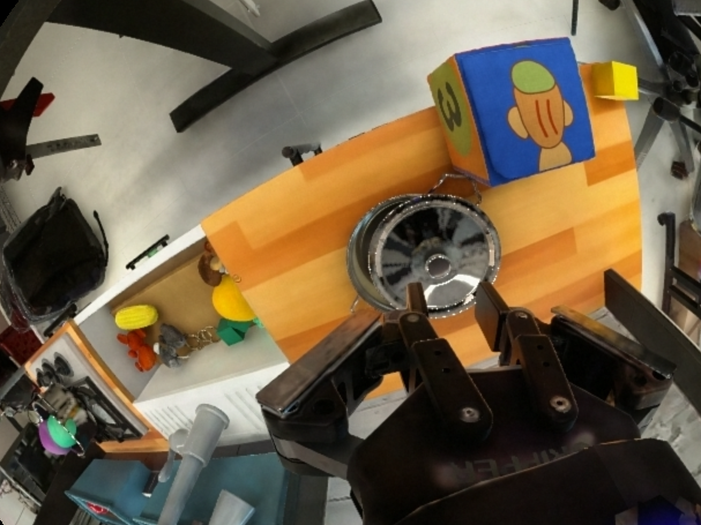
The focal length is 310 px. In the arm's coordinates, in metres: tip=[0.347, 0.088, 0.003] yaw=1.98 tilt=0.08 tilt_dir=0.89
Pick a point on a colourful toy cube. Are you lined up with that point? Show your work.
Colourful toy cube: pixel (524, 105)
Where the gripper would land: (434, 260)
Error right in the picture ≈ 0.040 m
Error up in the picture ≈ 0.104 m
Picture right, in the arm's axes = (cos(yaw), sin(yaw)) = (cos(1.98), sin(1.98)) = (-0.398, 0.917)
Picture up, in the arm's axes = (-sin(yaw), cos(yaw)) = (-0.917, -0.398)
Move = error right × picture right + error up × picture up = 0.040 × (-0.398, 0.917) + 0.104 × (-0.917, -0.398) = (-0.111, -0.005) m
Target = tip + move = (0.347, 0.088) + (-0.111, -0.005) = (0.236, 0.083) m
Distance to move = √((-0.111)² + (-0.005)²) = 0.111 m
Lined up (within 0.02 m)? 0.111 ≥ 0.02, so no
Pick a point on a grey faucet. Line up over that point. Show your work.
Grey faucet: pixel (207, 440)
Where the gripper would land: (434, 260)
Error right in the picture ≈ -0.252 m
Error up in the picture ≈ -0.226 m
Picture right, in the arm's axes = (cos(yaw), sin(yaw)) = (cos(1.98), sin(1.98)) = (-0.398, 0.917)
Picture up, in the arm's axes = (-sin(yaw), cos(yaw)) = (-0.917, -0.398)
Move = error right × picture right + error up × picture up = -0.252 × (-0.398, 0.917) + (-0.226) × (-0.917, -0.398) = (0.308, -0.141) m
Target = tip + move = (0.347, 0.088) + (0.308, -0.141) = (0.655, -0.053) m
Distance to move = √(0.308² + (-0.141)²) = 0.339 m
Lined up before the move (within 0.02 m)? 0.339 ≥ 0.02, so no
